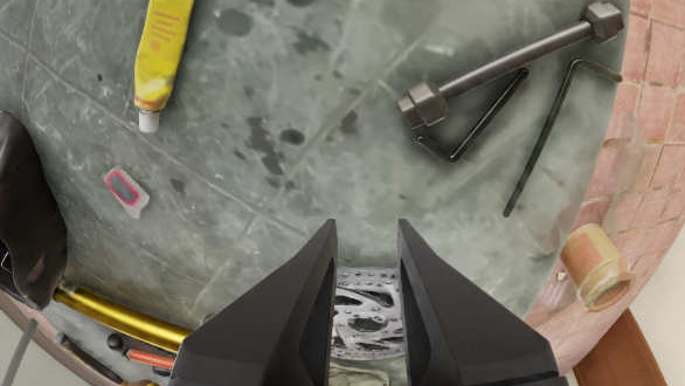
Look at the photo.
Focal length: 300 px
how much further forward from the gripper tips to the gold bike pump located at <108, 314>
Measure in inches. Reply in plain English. In the gripper's forward direction, the gap from the tips to the gold bike pump located at <108, 314> measures 1.2 in.
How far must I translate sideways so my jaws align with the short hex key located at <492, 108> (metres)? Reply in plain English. The left/right gap between the gripper fingers and the short hex key located at <492, 108> measures 0.063 m to the right.
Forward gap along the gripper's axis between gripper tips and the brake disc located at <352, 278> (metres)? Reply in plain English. Moving straight along its axis, the tool tip reaches the level of the brake disc located at <352, 278> after 0.055 m.
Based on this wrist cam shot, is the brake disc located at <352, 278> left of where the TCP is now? Yes.
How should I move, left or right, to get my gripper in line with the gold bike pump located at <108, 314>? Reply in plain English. From the hand's current position, the gold bike pump located at <108, 314> is to the left.
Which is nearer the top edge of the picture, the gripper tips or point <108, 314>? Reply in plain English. The gripper tips are nearer the top of the picture than point <108, 314>.
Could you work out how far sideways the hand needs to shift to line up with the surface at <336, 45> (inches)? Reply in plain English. The side-to-side move that centers the gripper on the surface at <336, 45> is 0.6 in to the left.
